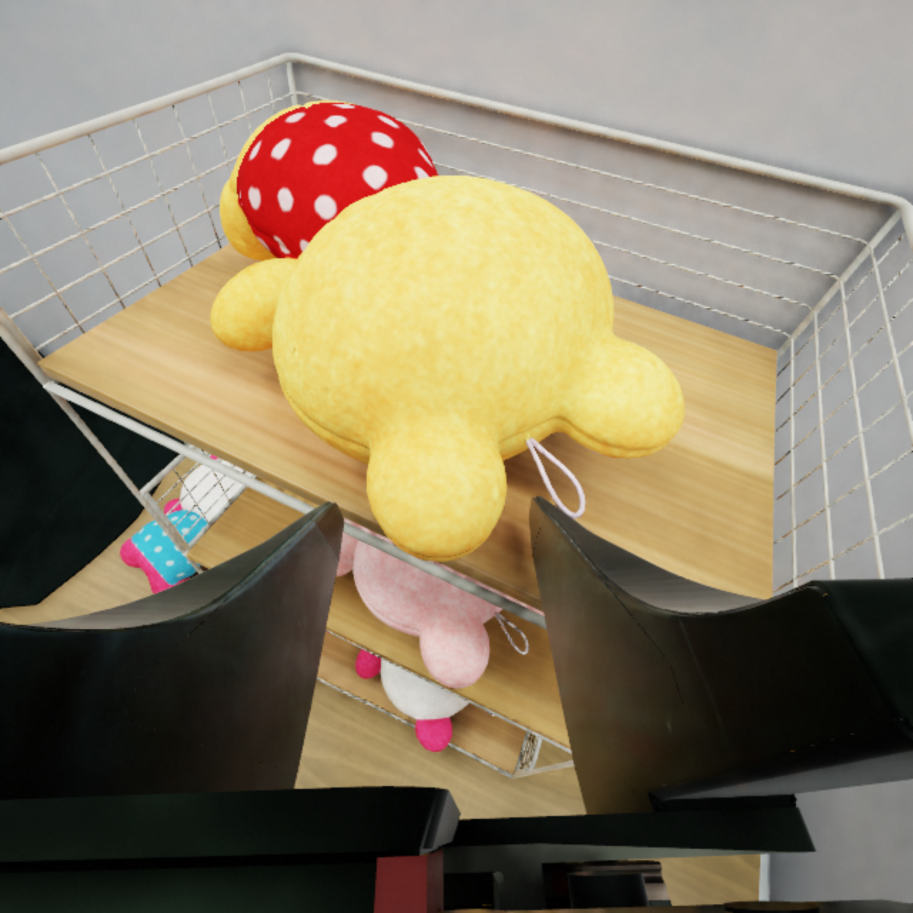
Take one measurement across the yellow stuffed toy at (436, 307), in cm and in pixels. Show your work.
True size ≈ 9.2 cm
Endpoints: (303, 422), (554, 206)
Apparent size = sqrt((554 - 303)^2 + (422 - 206)^2) = 331 px
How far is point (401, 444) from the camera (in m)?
0.113
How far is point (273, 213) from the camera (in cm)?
16.6
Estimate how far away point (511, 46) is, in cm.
20.7
